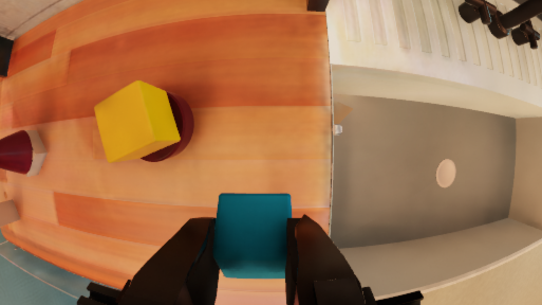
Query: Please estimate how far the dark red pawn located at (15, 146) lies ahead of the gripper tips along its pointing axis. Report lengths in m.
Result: About 0.03 metres, forward only.
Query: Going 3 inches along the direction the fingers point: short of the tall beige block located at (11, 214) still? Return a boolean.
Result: False
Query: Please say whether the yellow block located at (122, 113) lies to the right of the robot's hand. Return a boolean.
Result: False
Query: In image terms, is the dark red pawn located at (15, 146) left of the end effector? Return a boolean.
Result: True
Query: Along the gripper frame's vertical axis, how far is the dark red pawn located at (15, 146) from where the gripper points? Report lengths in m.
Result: The gripper's vertical error to the dark red pawn located at (15, 146), expressed in its own frame, is 0.03 metres up.
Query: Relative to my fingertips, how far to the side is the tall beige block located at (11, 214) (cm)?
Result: 27 centimetres left to line up with the tall beige block located at (11, 214).
